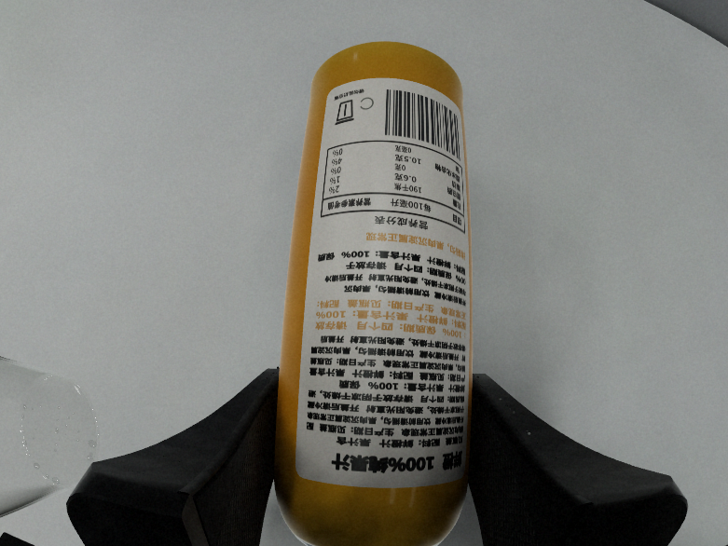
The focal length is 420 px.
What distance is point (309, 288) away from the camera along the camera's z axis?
100mm

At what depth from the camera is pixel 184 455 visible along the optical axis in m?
0.066

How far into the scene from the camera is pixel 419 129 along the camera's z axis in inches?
4.19

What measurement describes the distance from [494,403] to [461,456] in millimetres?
15

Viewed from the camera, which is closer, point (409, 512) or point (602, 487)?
point (602, 487)

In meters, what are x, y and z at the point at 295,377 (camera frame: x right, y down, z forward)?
(-0.016, 0.025, 0.096)

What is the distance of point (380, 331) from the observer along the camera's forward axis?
0.297ft

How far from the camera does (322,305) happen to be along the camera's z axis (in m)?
0.096

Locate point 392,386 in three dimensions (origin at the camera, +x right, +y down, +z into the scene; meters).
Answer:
(0.006, 0.024, 0.088)

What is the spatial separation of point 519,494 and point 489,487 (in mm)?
20

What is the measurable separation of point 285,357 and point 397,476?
0.131 feet

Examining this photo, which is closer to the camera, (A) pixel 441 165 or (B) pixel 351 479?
(B) pixel 351 479

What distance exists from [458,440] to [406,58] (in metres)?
0.105

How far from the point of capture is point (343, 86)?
0.372 ft

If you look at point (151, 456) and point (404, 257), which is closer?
point (151, 456)

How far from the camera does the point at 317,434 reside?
0.287ft

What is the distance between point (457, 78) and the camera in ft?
0.409

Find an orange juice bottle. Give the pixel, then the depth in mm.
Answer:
(389, 435), 85 mm
